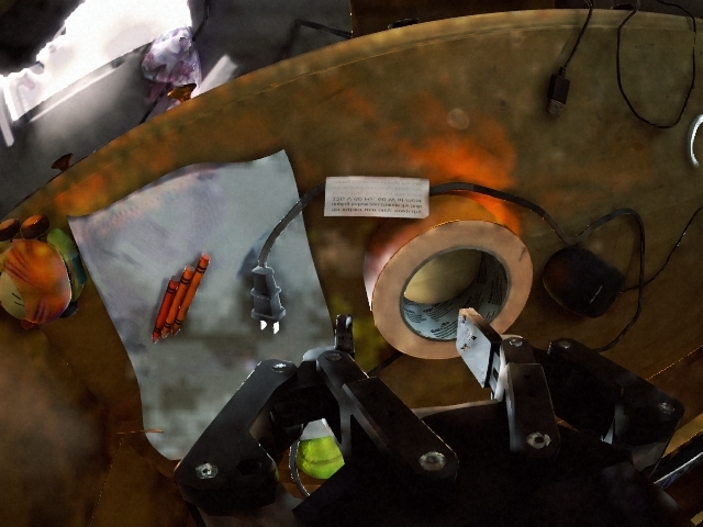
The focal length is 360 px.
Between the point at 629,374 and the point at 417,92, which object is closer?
the point at 629,374

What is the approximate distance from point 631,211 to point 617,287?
7.3cm

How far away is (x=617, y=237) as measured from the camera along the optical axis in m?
0.277

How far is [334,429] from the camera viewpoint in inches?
4.37

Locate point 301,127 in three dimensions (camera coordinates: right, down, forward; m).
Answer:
(-0.033, -0.090, 0.224)

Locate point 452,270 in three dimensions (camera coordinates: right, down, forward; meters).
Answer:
(0.082, 0.006, 0.284)

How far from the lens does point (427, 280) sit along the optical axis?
28.7 centimetres

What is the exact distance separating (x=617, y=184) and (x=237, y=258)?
33.1 centimetres

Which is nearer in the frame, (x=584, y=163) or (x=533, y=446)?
(x=533, y=446)

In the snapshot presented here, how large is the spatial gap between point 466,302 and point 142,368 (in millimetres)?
319

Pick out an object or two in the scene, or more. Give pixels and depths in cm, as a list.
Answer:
- orange crayon (173, 306): 27.3 cm
- tape roll (399, 251): 21.7 cm
- red crayon (158, 327): 28.2 cm
- black computer mouse (580, 275): 26.2 cm

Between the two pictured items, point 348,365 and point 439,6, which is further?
point 439,6

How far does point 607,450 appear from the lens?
65 mm

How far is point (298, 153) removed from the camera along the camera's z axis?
0.232m

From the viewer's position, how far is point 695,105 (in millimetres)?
210

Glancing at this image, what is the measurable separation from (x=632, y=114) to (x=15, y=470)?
2.151 ft

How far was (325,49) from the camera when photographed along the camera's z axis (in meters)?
0.205

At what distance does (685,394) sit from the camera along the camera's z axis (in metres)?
0.350
